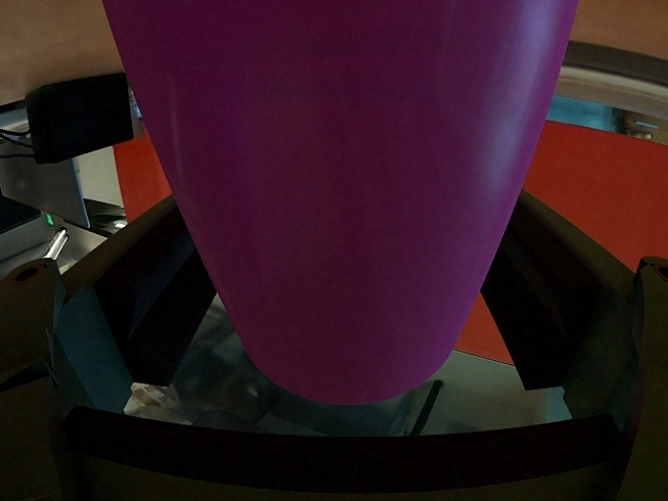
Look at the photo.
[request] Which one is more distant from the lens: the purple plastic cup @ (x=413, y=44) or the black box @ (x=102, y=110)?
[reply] The black box
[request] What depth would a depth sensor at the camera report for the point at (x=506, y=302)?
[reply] 71mm
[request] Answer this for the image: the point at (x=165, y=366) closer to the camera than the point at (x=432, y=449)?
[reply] No
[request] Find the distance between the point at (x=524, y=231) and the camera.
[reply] 63mm
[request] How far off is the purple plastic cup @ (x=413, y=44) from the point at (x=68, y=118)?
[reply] 522mm
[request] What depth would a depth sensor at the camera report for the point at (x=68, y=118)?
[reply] 385mm
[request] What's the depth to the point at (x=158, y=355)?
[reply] 60mm
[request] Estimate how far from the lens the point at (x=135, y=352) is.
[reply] 56mm
